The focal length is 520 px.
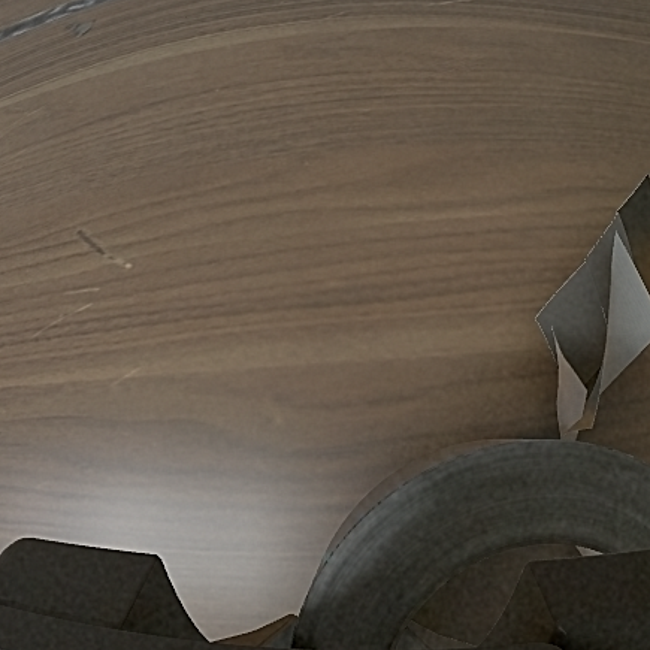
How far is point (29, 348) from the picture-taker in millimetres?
208

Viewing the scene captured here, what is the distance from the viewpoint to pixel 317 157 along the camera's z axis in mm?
218

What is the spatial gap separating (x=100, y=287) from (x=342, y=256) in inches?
4.14

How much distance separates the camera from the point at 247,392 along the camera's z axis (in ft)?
0.63

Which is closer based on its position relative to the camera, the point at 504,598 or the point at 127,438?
the point at 504,598

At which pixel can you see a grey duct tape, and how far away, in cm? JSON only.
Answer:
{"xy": [468, 522], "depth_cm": 11.6}

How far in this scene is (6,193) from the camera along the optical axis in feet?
0.77

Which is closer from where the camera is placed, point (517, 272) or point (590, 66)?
point (517, 272)

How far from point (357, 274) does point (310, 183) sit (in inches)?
1.85

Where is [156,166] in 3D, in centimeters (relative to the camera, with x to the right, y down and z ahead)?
(-7.9, -7.5, 22.7)

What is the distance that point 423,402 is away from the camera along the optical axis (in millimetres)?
184

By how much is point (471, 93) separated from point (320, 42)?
0.265 ft

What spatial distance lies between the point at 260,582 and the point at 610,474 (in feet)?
0.41

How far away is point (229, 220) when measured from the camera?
214 millimetres

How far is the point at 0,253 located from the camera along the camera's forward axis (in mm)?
225

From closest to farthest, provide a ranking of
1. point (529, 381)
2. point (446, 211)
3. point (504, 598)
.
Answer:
point (504, 598) → point (529, 381) → point (446, 211)

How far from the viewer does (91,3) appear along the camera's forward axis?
0.28m

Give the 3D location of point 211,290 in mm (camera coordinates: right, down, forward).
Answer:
(-46, -14, 205)
